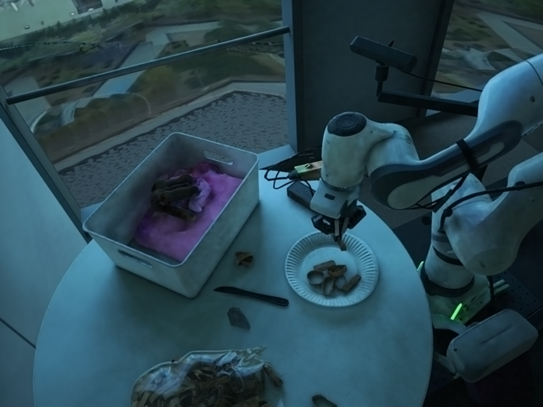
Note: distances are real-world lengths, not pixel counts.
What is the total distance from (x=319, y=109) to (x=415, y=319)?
77.20 inches

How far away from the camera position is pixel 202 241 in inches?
35.78

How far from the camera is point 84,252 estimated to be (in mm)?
1103

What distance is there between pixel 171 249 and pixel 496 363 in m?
0.770

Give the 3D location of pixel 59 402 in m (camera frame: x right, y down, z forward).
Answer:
(-0.441, 0.414, 0.844)

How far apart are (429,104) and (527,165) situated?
1.219 feet

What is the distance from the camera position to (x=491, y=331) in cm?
85.0

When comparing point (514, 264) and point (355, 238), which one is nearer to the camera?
point (355, 238)

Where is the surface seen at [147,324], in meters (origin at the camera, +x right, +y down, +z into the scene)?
(-0.288, 0.282, 0.945)

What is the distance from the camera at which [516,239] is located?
2.503 feet

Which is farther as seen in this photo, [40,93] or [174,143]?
[40,93]

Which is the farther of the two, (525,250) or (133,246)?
(525,250)

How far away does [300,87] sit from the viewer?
7.986 ft

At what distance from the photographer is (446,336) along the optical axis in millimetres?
1065

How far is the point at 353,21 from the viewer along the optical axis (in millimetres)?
2307

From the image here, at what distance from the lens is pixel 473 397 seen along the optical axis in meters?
0.918

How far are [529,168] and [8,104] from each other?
2142 millimetres
